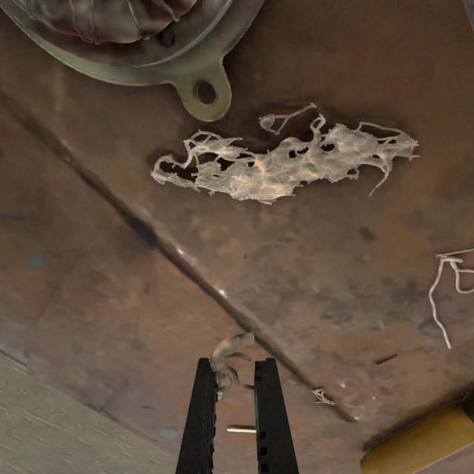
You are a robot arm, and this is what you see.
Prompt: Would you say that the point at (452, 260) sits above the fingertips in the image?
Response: yes

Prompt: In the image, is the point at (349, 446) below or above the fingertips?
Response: below

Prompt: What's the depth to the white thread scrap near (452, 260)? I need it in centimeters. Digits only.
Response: 18.0

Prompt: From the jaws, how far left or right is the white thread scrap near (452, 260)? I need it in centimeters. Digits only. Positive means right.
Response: 12.4

